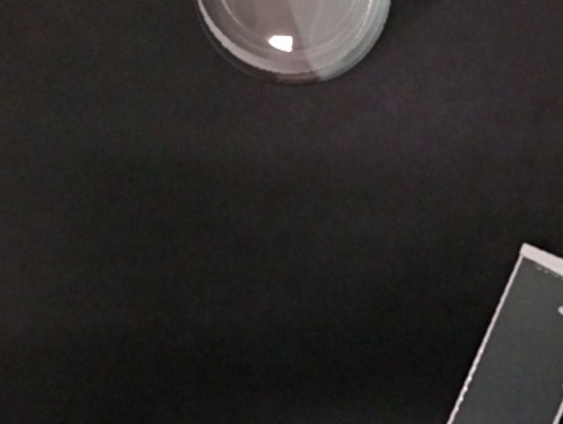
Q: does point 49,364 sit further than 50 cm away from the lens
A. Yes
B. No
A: B
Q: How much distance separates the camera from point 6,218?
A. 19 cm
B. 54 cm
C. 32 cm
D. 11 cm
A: C
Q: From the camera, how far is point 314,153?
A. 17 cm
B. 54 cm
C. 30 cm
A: C
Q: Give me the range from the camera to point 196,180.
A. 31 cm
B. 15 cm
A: A
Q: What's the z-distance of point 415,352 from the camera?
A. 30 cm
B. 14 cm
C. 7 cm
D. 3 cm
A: A
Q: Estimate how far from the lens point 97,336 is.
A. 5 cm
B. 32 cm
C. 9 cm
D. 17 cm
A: B
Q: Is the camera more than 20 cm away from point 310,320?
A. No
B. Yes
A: B
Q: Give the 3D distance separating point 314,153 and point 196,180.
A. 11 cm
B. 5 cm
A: B
